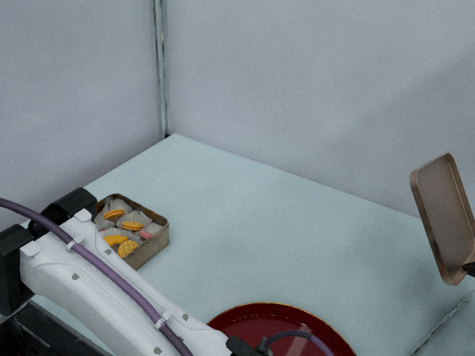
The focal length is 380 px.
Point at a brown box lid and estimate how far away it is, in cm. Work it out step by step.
Position in the image: (446, 219)
Edge pixels: (428, 160), (466, 274)
Apparent size = sqrt((466 - 428)**2 + (274 - 160)**2) = 120 px
Real size ~ 19.6 cm
Depth = focal length * real size / apparent size = 380 * 19.6 / 120 = 62.1 cm
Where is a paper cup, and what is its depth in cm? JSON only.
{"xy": [143, 220], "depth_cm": 92.1}
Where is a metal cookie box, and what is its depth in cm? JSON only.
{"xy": [147, 249], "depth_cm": 80.8}
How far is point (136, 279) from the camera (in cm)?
31.7
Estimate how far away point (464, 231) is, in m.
0.684
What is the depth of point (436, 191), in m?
0.639
